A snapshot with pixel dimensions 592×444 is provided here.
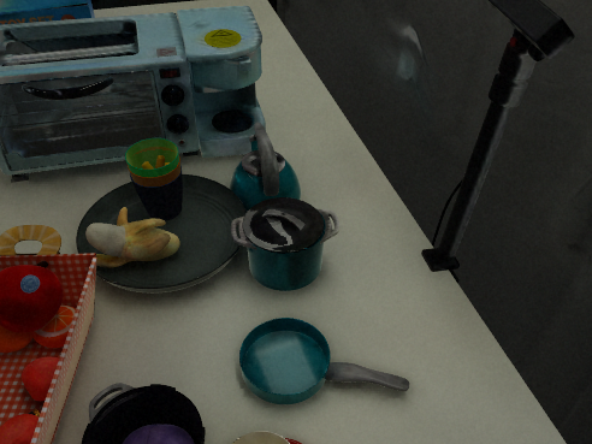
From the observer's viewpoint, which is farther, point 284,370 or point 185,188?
point 185,188

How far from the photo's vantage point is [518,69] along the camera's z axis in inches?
24.53

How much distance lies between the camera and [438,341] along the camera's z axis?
0.736 meters

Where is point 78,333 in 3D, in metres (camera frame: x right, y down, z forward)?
(-0.258, 0.134, 0.671)

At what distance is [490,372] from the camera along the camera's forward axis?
27.57 inches

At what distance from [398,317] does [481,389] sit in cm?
14.6

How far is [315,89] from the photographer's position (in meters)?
1.226

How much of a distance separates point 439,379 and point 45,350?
50.3cm

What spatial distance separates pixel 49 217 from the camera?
3.006 ft

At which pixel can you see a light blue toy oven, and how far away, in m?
(158,74), 0.893 m

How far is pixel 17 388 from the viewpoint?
0.678 meters

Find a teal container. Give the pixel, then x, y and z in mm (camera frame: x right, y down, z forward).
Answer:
[247, 182], at (-76, -62, 884)

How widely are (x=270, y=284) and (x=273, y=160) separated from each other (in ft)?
0.623

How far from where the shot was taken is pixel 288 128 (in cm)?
111.3

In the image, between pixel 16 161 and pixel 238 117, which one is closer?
pixel 16 161

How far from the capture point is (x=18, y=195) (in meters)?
0.955

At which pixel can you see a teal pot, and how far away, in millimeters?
(271, 271), 772 millimeters

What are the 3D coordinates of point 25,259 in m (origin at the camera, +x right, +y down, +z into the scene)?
(-0.340, 0.047, 0.717)

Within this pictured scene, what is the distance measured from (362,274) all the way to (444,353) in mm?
170

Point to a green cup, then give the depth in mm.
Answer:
(153, 147), 875 mm

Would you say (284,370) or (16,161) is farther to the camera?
(16,161)

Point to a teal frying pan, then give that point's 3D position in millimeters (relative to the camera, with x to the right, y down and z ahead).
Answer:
(282, 363), at (-18, 182, 708)
